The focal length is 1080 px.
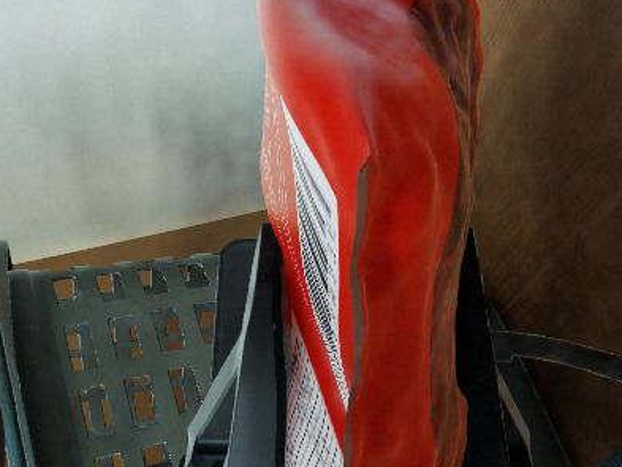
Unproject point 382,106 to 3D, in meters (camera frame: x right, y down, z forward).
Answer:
(0.006, -0.011, 0.090)

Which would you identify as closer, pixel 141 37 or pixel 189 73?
pixel 141 37

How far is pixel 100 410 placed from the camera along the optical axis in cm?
77.0

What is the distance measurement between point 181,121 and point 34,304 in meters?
0.303

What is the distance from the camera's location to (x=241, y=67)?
0.778 metres

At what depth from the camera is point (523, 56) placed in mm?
534

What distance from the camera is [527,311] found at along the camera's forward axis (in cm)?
59.2

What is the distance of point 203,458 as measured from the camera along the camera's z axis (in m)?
0.206

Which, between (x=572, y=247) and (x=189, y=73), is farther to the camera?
(x=189, y=73)

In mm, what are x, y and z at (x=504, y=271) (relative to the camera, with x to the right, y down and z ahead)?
(107, 21, 609)

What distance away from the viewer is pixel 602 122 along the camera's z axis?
48.1 centimetres

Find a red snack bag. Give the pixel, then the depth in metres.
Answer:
(363, 421), 0.098 metres

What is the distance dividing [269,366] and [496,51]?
0.431m

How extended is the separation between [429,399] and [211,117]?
736mm

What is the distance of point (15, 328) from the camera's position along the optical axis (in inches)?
21.21

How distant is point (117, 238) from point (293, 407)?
845mm

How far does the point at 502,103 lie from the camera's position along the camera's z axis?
0.566 m
